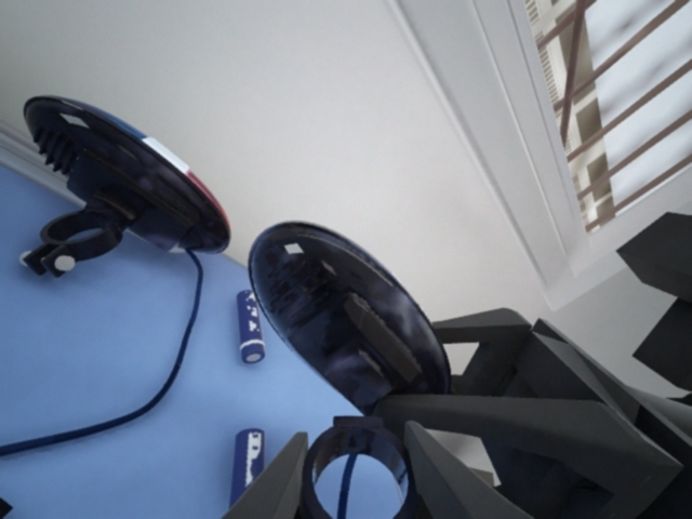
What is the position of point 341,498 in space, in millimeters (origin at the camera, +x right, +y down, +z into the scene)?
(-2, 75, 91)

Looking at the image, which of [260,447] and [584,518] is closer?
[584,518]

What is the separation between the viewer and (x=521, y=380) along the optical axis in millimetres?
171

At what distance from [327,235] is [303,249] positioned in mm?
10

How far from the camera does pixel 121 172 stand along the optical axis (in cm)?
14.2

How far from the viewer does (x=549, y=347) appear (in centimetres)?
13.7

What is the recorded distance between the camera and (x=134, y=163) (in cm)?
14.3

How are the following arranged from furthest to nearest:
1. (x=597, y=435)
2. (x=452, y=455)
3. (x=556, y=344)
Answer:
(x=556, y=344)
(x=597, y=435)
(x=452, y=455)

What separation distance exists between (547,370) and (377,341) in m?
0.088

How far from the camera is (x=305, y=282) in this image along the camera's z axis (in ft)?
0.323

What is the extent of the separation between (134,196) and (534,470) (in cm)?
20.8

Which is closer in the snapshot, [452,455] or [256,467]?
[452,455]

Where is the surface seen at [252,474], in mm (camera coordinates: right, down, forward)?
(-39, 89, 120)

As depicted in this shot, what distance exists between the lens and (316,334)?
0.325 ft

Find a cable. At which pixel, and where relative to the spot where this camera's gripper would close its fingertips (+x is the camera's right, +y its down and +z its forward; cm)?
[70, 435], offset (-9.2, 0.7, 1.7)

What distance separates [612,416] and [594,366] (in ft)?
0.149

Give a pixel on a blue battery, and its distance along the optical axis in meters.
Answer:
(244, 303), 0.193 meters

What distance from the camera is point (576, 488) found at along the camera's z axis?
9.8cm

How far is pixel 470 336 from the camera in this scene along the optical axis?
14.7 cm
